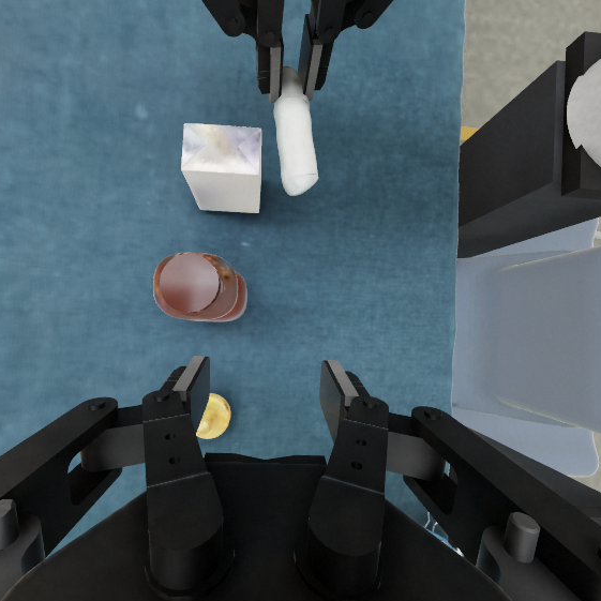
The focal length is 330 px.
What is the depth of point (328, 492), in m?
0.061
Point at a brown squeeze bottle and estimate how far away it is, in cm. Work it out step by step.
Position in the image: (205, 274)
Opposite edges: (200, 252), (200, 321)
Size in the image = 321 − 252 = 69 px
Real size ≈ 4.5 cm
Depth = focal length × real size / size in the image = 330 × 4.5 / 69 = 21.5 cm
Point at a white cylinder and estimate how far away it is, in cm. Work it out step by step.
Position in the image: (289, 149)
Opposite edges: (290, 97), (301, 193)
Size in the image = √((301 − 290)² + (193 − 97)²) = 97 px
Real size ≈ 5.9 cm
Depth = focal length × real size / size in the image = 330 × 5.9 / 97 = 20.1 cm
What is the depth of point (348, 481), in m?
0.067
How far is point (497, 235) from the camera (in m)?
0.550
